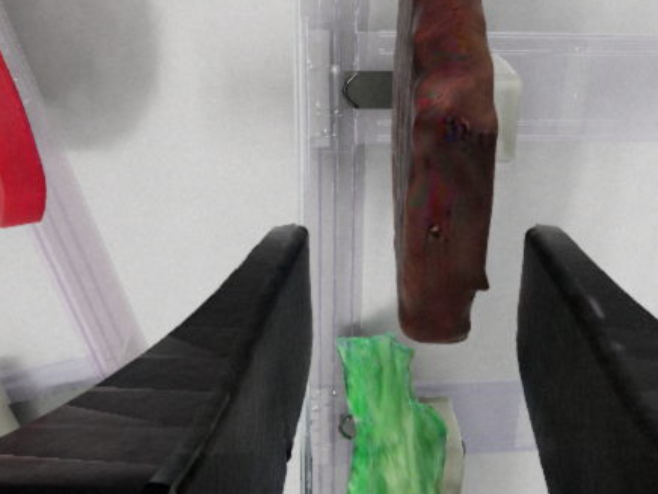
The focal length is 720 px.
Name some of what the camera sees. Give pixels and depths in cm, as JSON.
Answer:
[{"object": "green lettuce", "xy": [379, 378], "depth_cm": 24.1}]

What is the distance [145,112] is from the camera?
0.22m

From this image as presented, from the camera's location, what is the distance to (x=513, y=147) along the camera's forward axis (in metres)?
0.19

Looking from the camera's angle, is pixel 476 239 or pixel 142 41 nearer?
pixel 476 239

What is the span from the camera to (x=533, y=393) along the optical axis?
112mm

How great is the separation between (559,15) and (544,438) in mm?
145

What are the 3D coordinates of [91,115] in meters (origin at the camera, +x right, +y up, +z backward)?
(-0.071, 0.039, -0.220)

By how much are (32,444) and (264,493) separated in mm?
37

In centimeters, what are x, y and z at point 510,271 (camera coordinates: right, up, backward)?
(6.3, -0.8, -24.8)

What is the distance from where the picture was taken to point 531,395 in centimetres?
11.2

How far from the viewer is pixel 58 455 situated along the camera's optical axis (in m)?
0.06

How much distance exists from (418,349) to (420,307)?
119mm

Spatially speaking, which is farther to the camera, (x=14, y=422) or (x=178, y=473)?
(x=14, y=422)

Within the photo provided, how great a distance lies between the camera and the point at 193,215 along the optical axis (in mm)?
235

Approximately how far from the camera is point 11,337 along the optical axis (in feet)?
0.84

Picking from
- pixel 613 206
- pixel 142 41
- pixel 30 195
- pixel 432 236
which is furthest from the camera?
pixel 613 206

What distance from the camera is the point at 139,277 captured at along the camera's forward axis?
9.67 inches

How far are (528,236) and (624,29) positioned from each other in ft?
0.42
